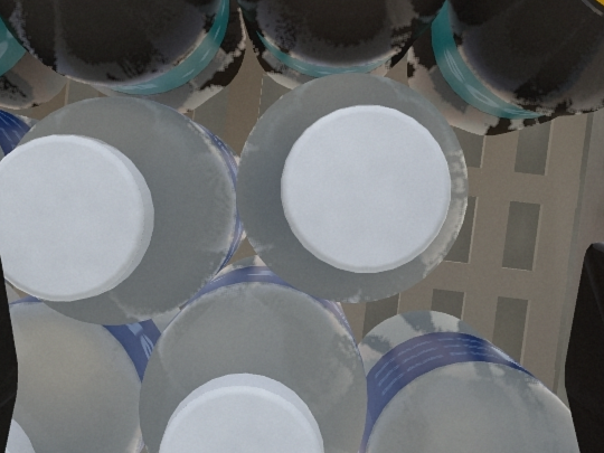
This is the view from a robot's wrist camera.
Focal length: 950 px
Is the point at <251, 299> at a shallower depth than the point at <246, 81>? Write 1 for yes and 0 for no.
1
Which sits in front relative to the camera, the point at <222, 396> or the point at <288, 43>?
It looks like the point at <222, 396> is nearer.
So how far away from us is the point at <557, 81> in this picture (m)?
Around 0.20 meters.
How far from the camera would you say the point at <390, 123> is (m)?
0.16 meters from the camera.
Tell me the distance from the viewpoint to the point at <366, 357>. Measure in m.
Roughly 0.30 meters from the viewpoint.
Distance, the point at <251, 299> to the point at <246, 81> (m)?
Around 0.14 meters.
